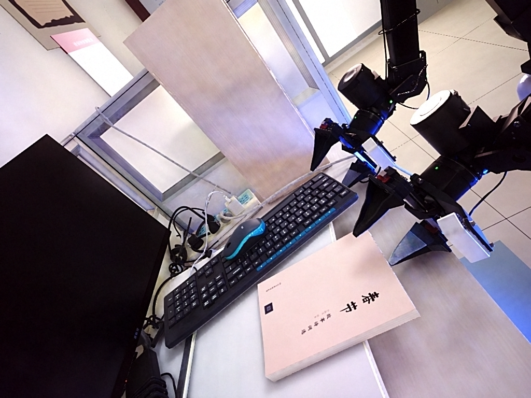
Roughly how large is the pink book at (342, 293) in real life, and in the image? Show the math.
Actual span ≈ 21.0 cm
Opposite edges: (261, 330), (392, 271)
Span in the image = √((392 − 261)² + (330 − 271)²) = 144 px
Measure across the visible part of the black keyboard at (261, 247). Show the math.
Actual span ≈ 44.1 cm
Opposite edges: (164, 326), (341, 183)
Span in the image = √((341 − 164)² + (326 − 183)²) = 228 px
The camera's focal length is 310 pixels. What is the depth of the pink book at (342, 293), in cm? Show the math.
Distance from the camera = focal length × actual span / span in the image = 310 × 21.0 / 144 = 45.2 cm
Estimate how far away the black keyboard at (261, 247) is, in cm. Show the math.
Distance from the camera = focal length × actual span / span in the image = 310 × 44.1 / 228 = 60.0 cm
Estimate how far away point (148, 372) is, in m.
0.526
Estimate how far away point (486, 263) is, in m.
1.136
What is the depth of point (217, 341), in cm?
52.9
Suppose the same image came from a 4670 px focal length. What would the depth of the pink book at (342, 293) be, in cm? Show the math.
Distance from the camera = focal length × actual span / span in the image = 4670 × 21.0 / 144 = 681.0 cm
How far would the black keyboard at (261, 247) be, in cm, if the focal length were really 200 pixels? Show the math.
Distance from the camera = focal length × actual span / span in the image = 200 × 44.1 / 228 = 38.7 cm
